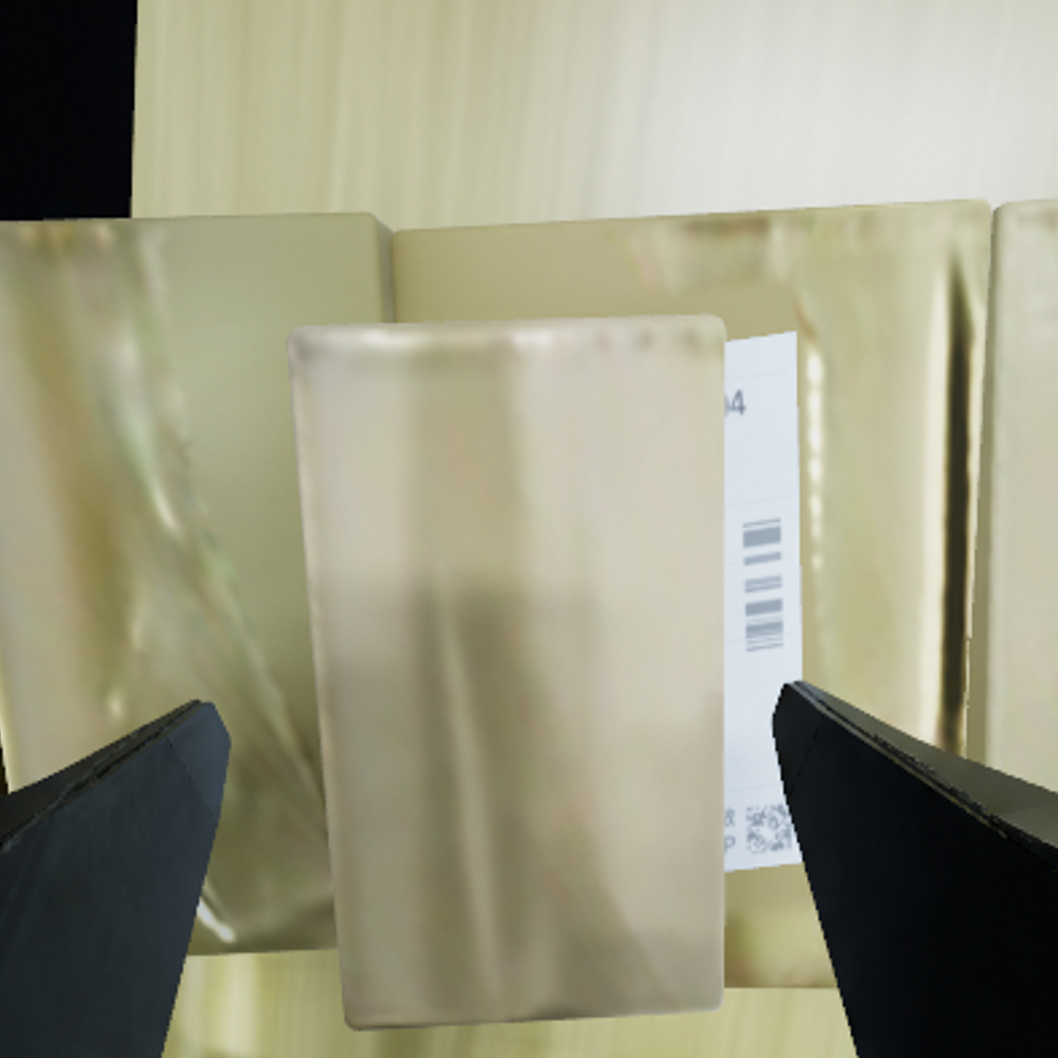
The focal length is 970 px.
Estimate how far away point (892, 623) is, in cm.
23.2
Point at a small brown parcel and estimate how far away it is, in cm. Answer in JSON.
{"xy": [577, 617], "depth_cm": 17.8}
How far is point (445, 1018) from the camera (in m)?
0.193
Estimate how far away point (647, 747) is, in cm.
18.4
